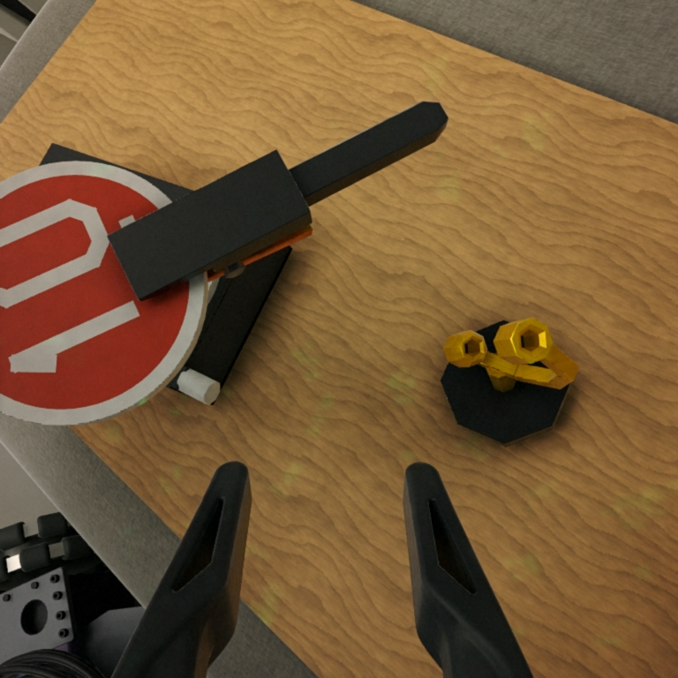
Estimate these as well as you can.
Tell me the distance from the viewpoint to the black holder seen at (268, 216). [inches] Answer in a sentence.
The range from the camera to the black holder seen at (268, 216) is 5.7 inches.
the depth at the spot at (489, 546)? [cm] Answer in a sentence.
Seen from the camera, the spot at (489, 546) lies at a depth of 24.2 centimeters.
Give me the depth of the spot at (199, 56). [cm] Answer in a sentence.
The spot at (199, 56) lies at roughly 36.7 centimeters from the camera.
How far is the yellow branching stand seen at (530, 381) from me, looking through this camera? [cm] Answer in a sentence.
The camera sees the yellow branching stand seen at (530, 381) at a depth of 21.8 centimeters.
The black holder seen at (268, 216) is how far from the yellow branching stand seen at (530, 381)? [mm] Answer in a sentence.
Between the yellow branching stand seen at (530, 381) and the black holder seen at (268, 216), the distance is 118 millimeters.
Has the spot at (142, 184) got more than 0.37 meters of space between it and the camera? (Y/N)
N
